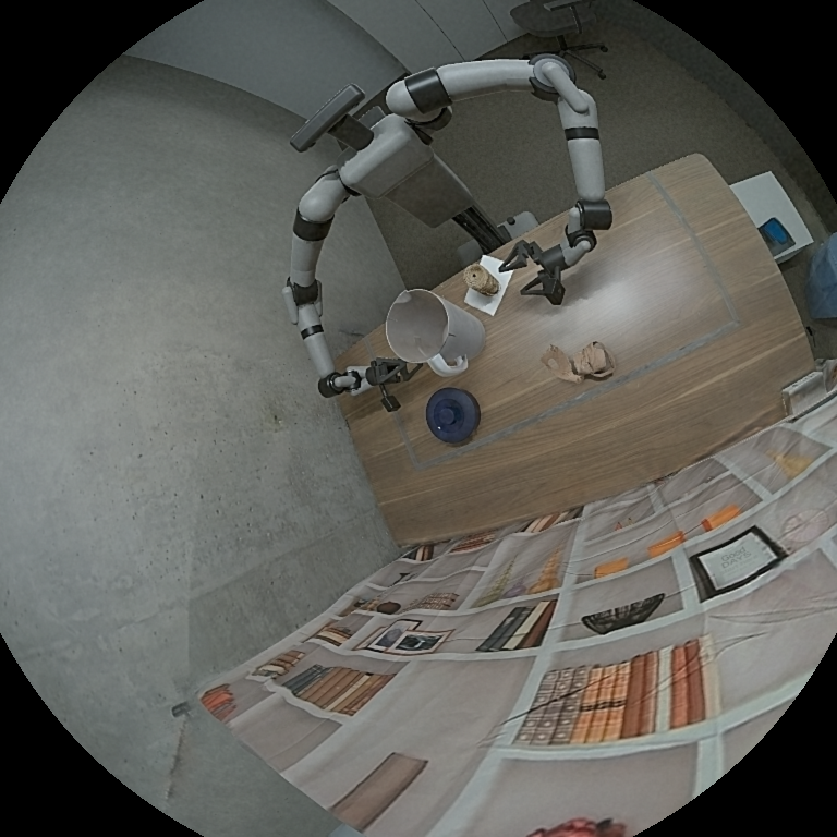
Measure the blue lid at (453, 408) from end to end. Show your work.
True span: about 15.6 cm
Opposite edges: (453, 387), (453, 443)
Span in pixels = 443 - 387 = 56 px
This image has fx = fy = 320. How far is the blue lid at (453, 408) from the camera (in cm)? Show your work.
Distance from the camera = focal length * true span / span in pixels = 320 * 15.6 / 56 = 89.1 cm
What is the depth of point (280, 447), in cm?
92.8
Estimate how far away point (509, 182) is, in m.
1.508
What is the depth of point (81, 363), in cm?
48.7
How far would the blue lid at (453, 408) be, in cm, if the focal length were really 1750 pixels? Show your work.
Distance from the camera = focal length * true span / span in pixels = 1750 * 15.6 / 56 = 487.5 cm
